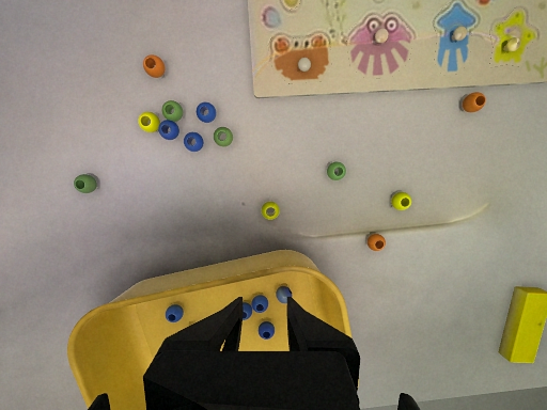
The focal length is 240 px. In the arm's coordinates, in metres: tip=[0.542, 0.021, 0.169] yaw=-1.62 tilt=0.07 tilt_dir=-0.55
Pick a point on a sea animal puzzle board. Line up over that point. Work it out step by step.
Sea animal puzzle board: pixel (324, 20)
Where the gripper would land: (265, 255)
Offset right in the picture ~ 0.057 m
Offset up in the picture ~ 0.229 m
Picture right, in the arm's axes = (cos(yaw), sin(yaw)) = (cos(-1.62), sin(-1.62)) = (-0.049, -0.999)
Picture up, in the arm's axes = (-sin(yaw), cos(yaw)) = (0.999, -0.049)
Move = offset right * picture right + offset up * picture up = 0.057 * (-0.049, -0.999) + 0.229 * (0.999, -0.049) = (0.226, -0.068) m
Target = tip + move = (0.542, 0.021) + (0.226, -0.068) = (0.768, -0.047) m
Length of the move = sqrt(0.226**2 + (-0.068)**2) = 0.236 m
Lined up already (within 0.02 m)? 0.236 >= 0.02, so no
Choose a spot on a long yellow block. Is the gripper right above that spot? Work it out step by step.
Long yellow block: pixel (519, 344)
Where the gripper would land: (265, 255)
Offset right in the picture ~ 0.295 m
Offset up in the picture ~ -0.110 m
Picture right, in the arm's axes = (cos(yaw), sin(yaw)) = (cos(-1.62), sin(-1.62)) = (-0.049, -0.999)
Picture up, in the arm's axes = (-sin(yaw), cos(yaw)) = (0.999, -0.049)
Move = offset right * picture right + offset up * picture up = 0.295 * (-0.049, -0.999) + (-0.110) * (0.999, -0.049) = (-0.124, -0.289) m
Target = tip + move = (0.542, 0.021) + (-0.124, -0.289) = (0.418, -0.268) m
Length of the move = sqrt((-0.124)**2 + (-0.289)**2) = 0.314 m
Lined up (within 0.02 m)? 0.314 >= 0.02, so no
